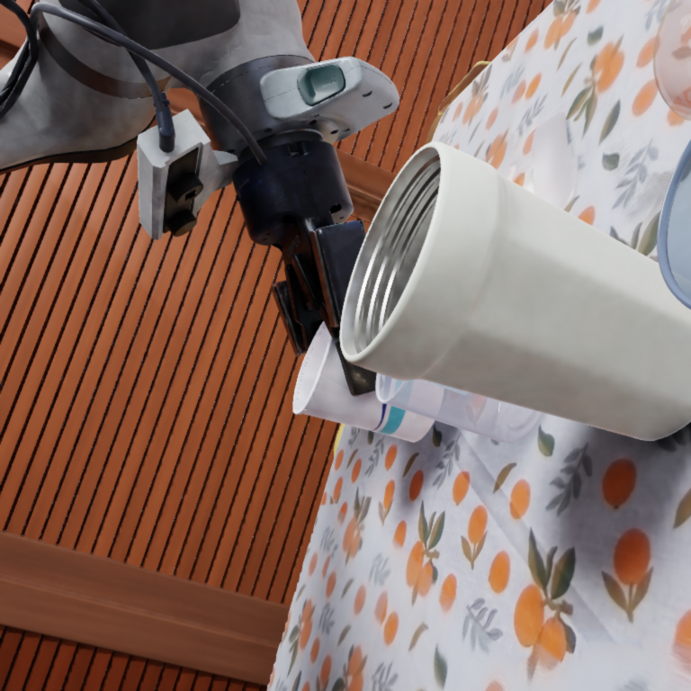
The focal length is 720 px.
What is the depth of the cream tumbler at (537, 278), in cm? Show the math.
True span ≈ 7.5 cm
Edges: (507, 402), (555, 206)
Span in pixels = √((555 - 507)² + (402 - 206)²) = 202 px
Depth = focal length · true span / span in pixels = 720 · 7.5 / 202 = 26.7 cm
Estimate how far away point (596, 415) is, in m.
0.277
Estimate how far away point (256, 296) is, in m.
1.169
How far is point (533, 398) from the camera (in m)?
0.269
